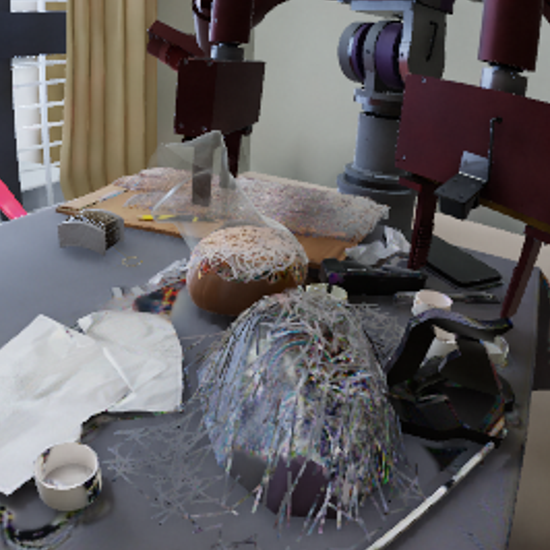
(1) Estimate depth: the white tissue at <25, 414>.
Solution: Around 29.6cm.
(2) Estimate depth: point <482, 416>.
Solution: Around 32.1cm.
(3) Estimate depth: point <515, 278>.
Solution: Around 35.0cm.
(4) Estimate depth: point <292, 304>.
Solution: Around 35.9cm.
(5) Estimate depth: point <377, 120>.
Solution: Around 83.0cm.
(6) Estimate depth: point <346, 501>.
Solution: Around 25.7cm.
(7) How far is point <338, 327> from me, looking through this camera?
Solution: Around 34.7cm.
